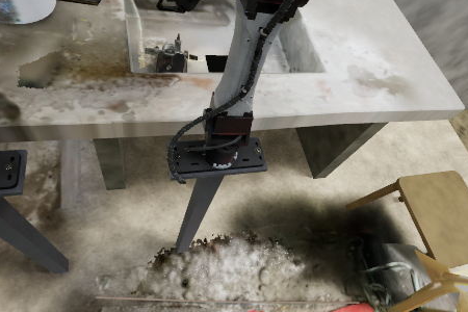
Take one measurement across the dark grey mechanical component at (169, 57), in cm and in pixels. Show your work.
True size ≈ 11.5 cm
Endpoints: (152, 65), (187, 50)
Apparent size = √((187 - 152)² + (65 - 50)²) = 38 px
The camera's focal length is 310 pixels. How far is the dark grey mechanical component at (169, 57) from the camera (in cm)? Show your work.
Depth = focal length × true size / apparent size = 310 × 11.5 / 38 = 93.8 cm
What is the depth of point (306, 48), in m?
1.020
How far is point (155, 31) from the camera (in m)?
1.033
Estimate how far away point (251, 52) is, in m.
0.437
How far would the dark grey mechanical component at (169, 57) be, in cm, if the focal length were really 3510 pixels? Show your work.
Depth = focal length × true size / apparent size = 3510 × 11.5 / 38 = 1062.2 cm
